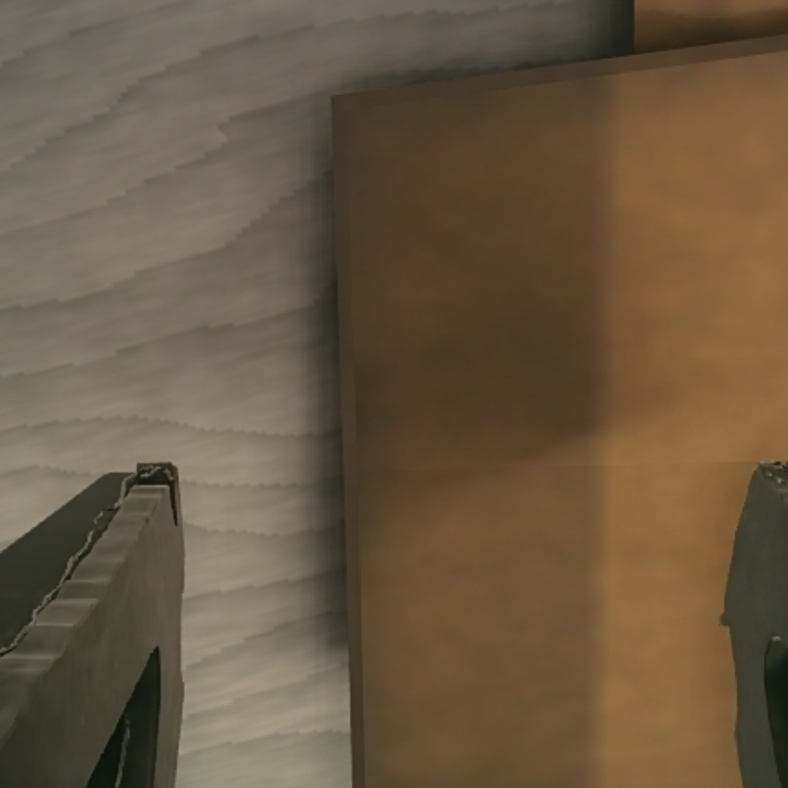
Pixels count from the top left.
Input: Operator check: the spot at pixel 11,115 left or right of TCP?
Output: left
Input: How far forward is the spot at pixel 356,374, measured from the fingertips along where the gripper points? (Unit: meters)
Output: 0.017 meters
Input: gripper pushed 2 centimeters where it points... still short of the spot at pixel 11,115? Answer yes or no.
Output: yes
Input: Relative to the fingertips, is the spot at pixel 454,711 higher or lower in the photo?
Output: lower
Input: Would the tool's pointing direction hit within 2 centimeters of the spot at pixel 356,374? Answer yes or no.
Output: yes
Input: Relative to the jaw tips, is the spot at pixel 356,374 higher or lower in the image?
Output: higher
